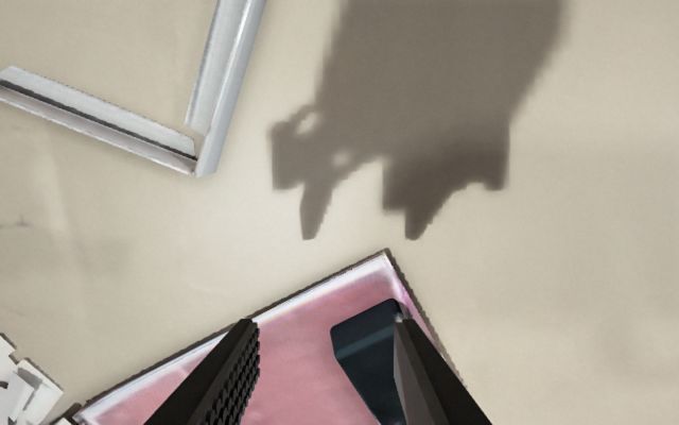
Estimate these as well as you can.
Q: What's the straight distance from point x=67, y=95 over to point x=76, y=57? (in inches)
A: About 0.8 in.
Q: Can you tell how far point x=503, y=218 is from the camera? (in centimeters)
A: About 19.8 cm.
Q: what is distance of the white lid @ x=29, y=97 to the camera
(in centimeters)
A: About 17.8 cm.
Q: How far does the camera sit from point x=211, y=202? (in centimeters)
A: About 19.5 cm.
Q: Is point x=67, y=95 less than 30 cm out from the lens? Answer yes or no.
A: Yes.
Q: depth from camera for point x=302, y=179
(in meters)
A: About 0.192 m.
